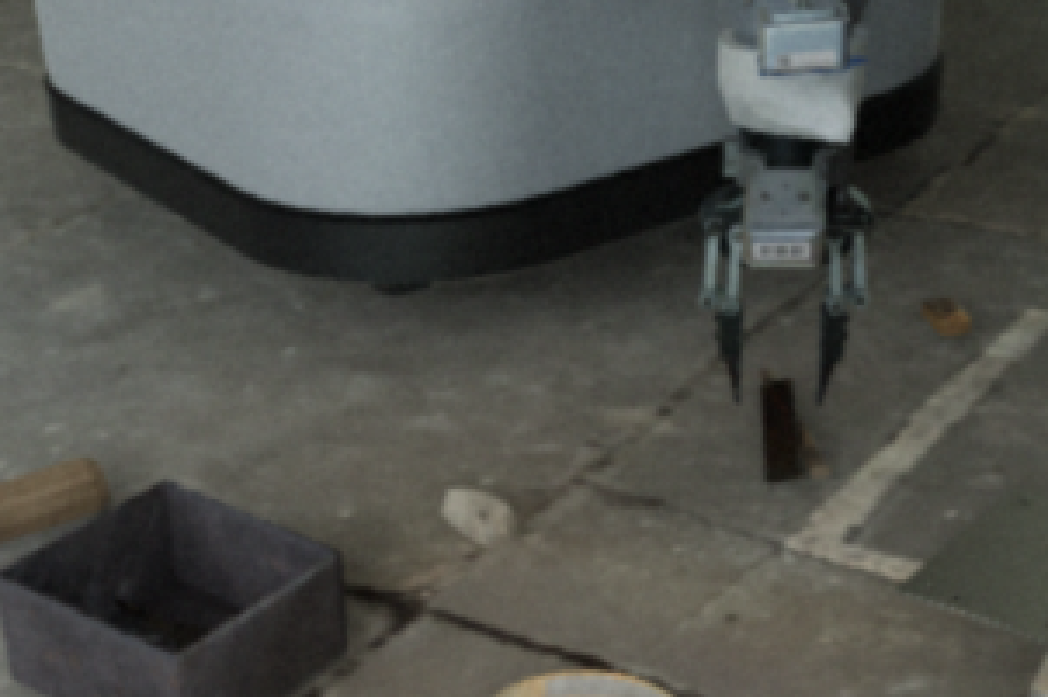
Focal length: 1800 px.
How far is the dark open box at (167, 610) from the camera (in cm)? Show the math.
Actual span ≈ 15.0 cm
Edges: (41, 547), (311, 682)
Span in pixels = √((311 − 41)² + (682 − 547)²) = 302 px
Depth = focal length × actual span / span in pixels = 1800 × 15.0 / 302 = 89.4 cm
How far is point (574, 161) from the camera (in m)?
1.148
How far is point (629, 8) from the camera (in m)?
1.121
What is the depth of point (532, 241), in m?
1.155
